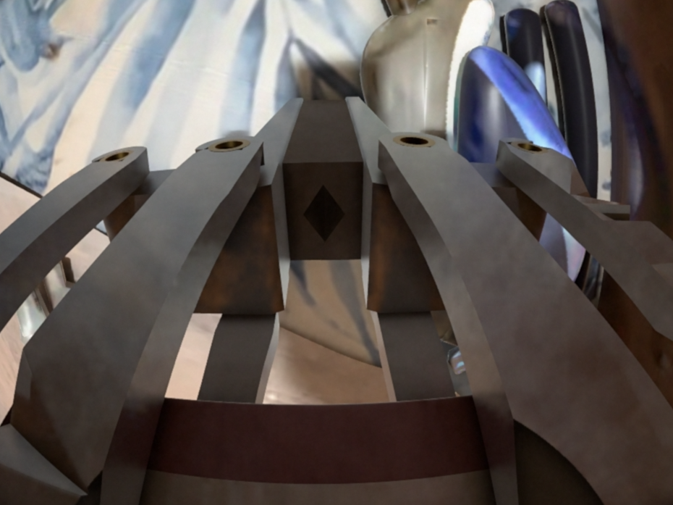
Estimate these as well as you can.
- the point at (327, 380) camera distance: 162 mm
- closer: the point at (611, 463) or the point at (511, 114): the point at (611, 463)
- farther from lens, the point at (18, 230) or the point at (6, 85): the point at (6, 85)
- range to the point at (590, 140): 113 mm
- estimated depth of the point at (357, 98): 107 mm
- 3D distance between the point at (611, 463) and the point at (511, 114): 105 mm
